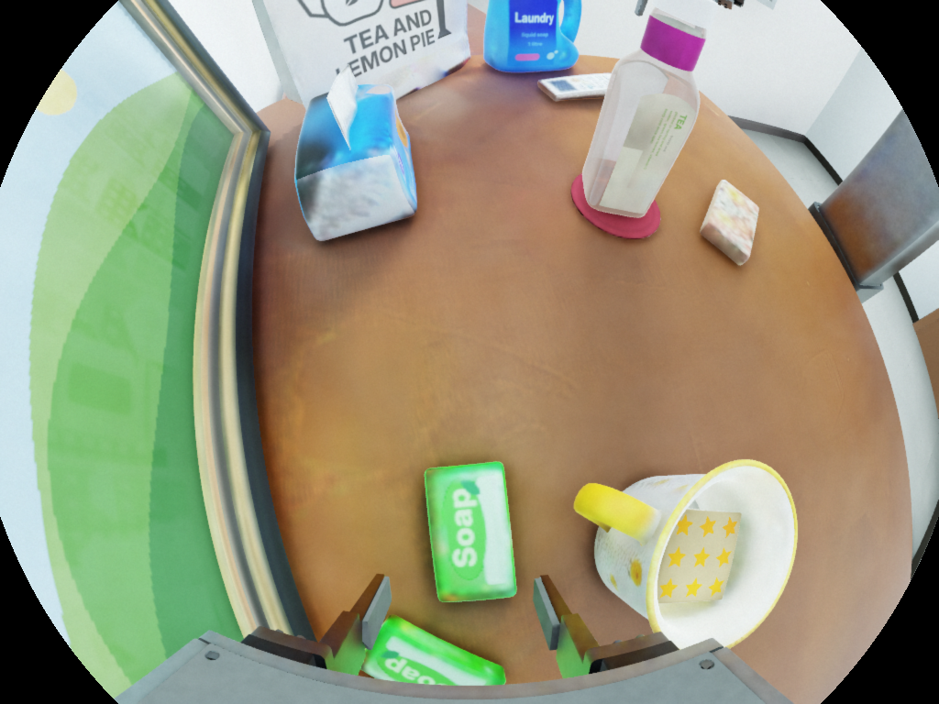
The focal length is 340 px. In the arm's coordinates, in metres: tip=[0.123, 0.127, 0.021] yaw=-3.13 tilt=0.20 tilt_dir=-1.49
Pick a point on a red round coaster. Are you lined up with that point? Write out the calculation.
Red round coaster: pixel (647, 222)
Where the gripper would land: (463, 576)
Gap right in the picture: about 0.164 m
Gap up in the picture: about 0.266 m
Picture right, in the arm's axes = (cos(yaw), sin(yaw)) = (cos(-3.13), sin(-3.13)) = (-1.000, -0.012)
Picture up, in the arm's axes = (-sin(yaw), cos(yaw)) = (0.012, -1.000)
Move = gap right * picture right + gap up * picture up = 0.164 * (-1.000, -0.012) + 0.266 * (0.012, -1.000) = (-0.161, -0.268) m
New position = tip + move = (0.123, 0.127) + (-0.161, -0.268) = (-0.038, -0.141) m
Distance to move = sqrt((-0.161)^2 + (-0.268)^2) = 0.313 m
Lined up (within 0.02 m)? 0.313 >= 0.02, so no
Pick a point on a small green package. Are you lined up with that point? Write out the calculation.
Small green package: pixel (474, 493)
Where the gripper would land: (463, 576)
Gap right in the picture: about 0.006 m
Gap up in the picture: about 0.050 m
Picture right, in the arm's axes = (cos(yaw), sin(yaw)) = (cos(-3.13), sin(-3.13)) = (-1.000, -0.012)
Picture up, in the arm's axes = (-sin(yaw), cos(yaw)) = (0.012, -1.000)
Move = gap right * picture right + gap up * picture up = 0.006 * (-1.000, -0.012) + 0.050 * (0.012, -1.000) = (-0.005, -0.050) m
New position = tip + move = (0.123, 0.127) + (-0.005, -0.050) = (0.118, 0.077) m
Distance to move = sqrt((-0.005)^2 + (-0.050)^2) = 0.050 m
Lined up (within 0.02 m)? 0.050 >= 0.02, so no
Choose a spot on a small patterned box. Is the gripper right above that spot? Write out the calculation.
Small patterned box: pixel (728, 218)
Where the gripper would land: (463, 576)
Gap right in the picture: about 0.260 m
Gap up in the picture: about 0.275 m
Picture right, in the arm's axes = (cos(yaw), sin(yaw)) = (cos(-3.13), sin(-3.13)) = (-1.000, -0.012)
Picture up, in the arm's axes = (-sin(yaw), cos(yaw)) = (0.012, -1.000)
Move = gap right * picture right + gap up * picture up = 0.260 * (-1.000, -0.012) + 0.275 * (0.012, -1.000) = (-0.257, -0.278) m
New position = tip + move = (0.123, 0.127) + (-0.257, -0.278) = (-0.134, -0.151) m
Distance to move = sqrt((-0.257)^2 + (-0.278)^2) = 0.379 m
Lined up (within 0.02 m)? 0.379 >= 0.02, so no
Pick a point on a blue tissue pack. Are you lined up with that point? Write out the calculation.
Blue tissue pack: pixel (341, 171)
Where the gripper would land: (463, 576)
Gap right in the picture: about -0.087 m
Gap up in the picture: about 0.251 m
Picture right, in the arm's axes = (cos(yaw), sin(yaw)) = (cos(-3.13), sin(-3.13)) = (-1.000, -0.012)
Picture up, in the arm's axes = (-sin(yaw), cos(yaw)) = (0.012, -1.000)
Move = gap right * picture right + gap up * picture up = -0.087 * (-1.000, -0.012) + 0.251 * (0.012, -1.000) = (0.090, -0.250) m
New position = tip + move = (0.123, 0.127) + (0.090, -0.250) = (0.213, -0.123) m
Distance to move = sqrt(0.090^2 + (-0.250)^2) = 0.266 m
Lined up (within 0.02 m)? 0.266 >= 0.02, so no
